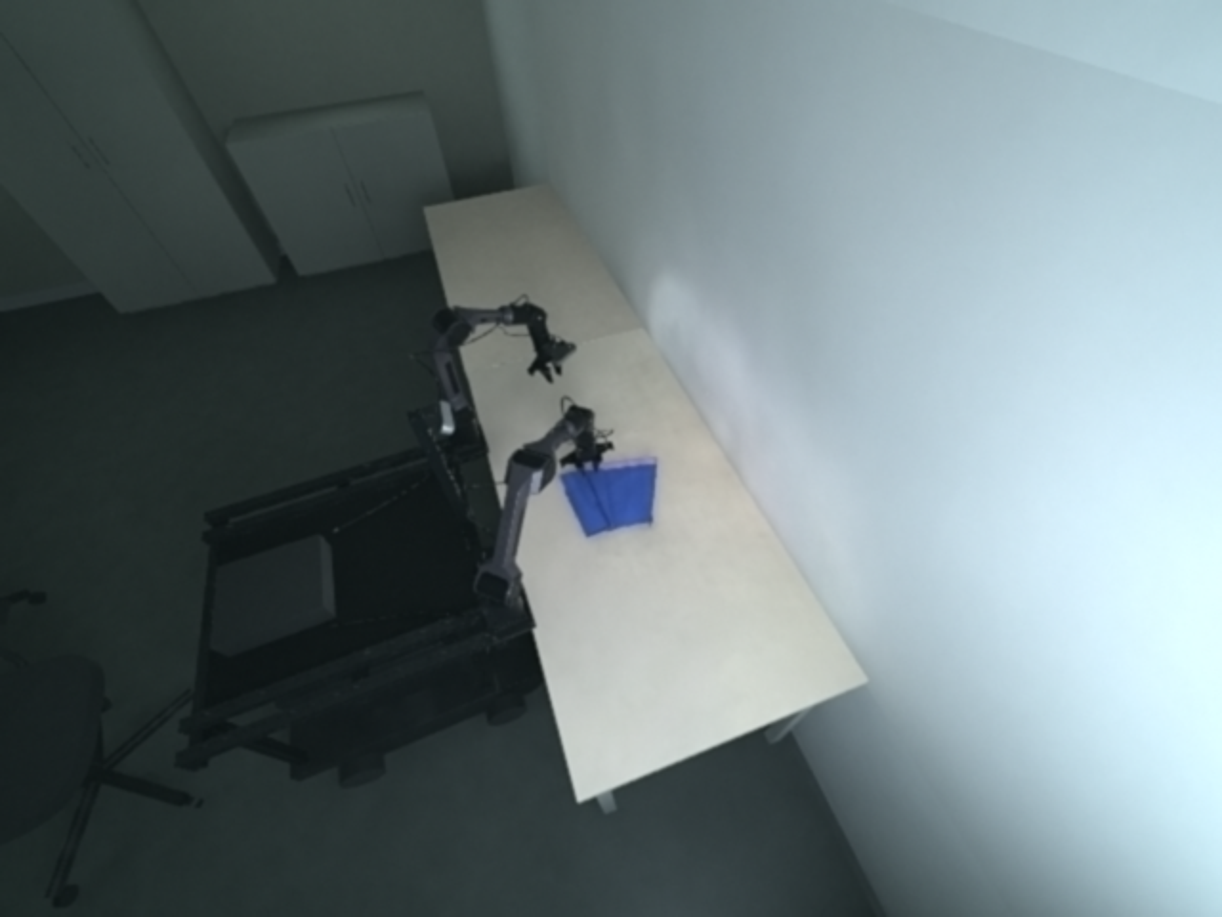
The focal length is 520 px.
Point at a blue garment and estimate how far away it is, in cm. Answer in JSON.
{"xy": [615, 507], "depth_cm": 150.6}
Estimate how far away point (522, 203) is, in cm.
273.9
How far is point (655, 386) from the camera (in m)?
1.827
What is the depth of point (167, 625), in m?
2.141
